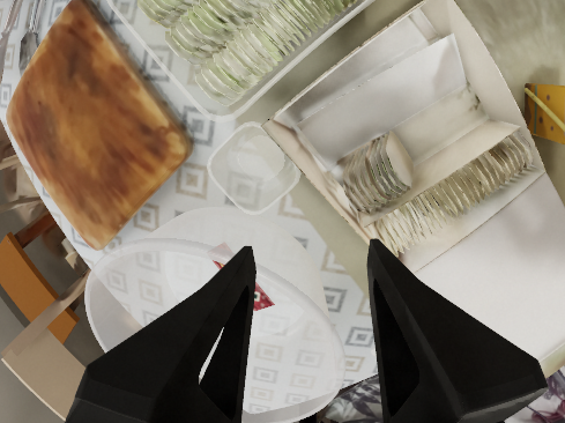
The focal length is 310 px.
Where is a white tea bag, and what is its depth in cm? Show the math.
Pixel: (404, 163)
Opposite edges: (388, 138), (412, 186)
Span in pixels = sqrt((412 - 388)**2 + (186 - 138)**2) = 54 px
True span ~ 4.3 cm
Distance = focal length * true span / span in pixels = 310 * 4.3 / 54 = 24.7 cm
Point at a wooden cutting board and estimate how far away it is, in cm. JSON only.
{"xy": [101, 155], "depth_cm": 24.5}
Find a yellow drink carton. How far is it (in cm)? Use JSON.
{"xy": [551, 109], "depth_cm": 20.7}
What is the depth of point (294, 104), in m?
0.252
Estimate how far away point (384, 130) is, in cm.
25.4
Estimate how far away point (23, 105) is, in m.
0.229
